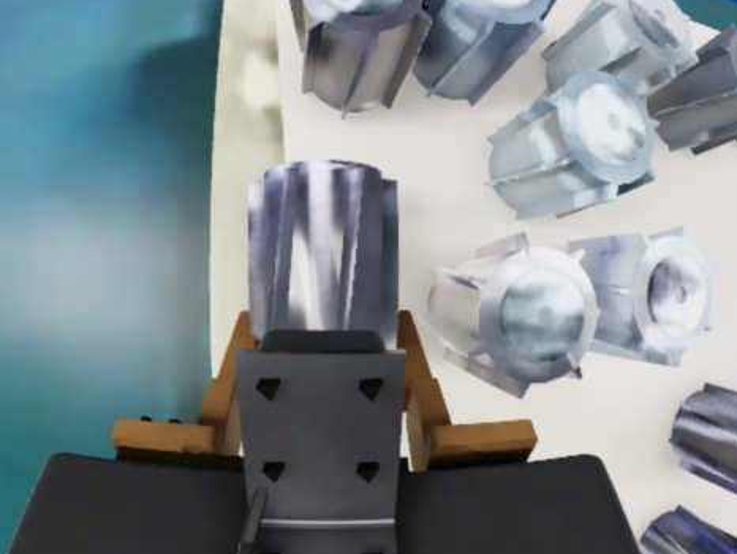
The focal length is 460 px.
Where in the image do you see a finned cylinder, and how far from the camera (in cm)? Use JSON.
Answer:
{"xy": [718, 447], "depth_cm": 16.7}

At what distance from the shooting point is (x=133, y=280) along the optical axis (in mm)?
193

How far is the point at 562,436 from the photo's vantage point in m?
0.198

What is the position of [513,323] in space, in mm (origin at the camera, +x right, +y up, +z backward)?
(40, -13, -123)

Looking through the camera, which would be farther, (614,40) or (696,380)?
(696,380)

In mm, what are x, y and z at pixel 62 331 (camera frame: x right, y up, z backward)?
(-149, -27, -189)

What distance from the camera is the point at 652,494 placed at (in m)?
0.203

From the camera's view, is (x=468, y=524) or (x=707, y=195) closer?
(x=468, y=524)

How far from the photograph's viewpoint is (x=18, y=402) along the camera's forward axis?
0.185 metres

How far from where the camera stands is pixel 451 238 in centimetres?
19.5

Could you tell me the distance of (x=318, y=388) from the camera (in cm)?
7.2

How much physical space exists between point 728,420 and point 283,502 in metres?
0.213

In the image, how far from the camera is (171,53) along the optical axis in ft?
0.647

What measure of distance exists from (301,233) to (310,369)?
0.068 metres

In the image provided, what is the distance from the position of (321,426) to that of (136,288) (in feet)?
0.515

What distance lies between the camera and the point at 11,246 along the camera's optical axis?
18.7 cm

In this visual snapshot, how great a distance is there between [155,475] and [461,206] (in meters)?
0.158

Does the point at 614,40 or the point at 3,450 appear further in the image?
the point at 3,450
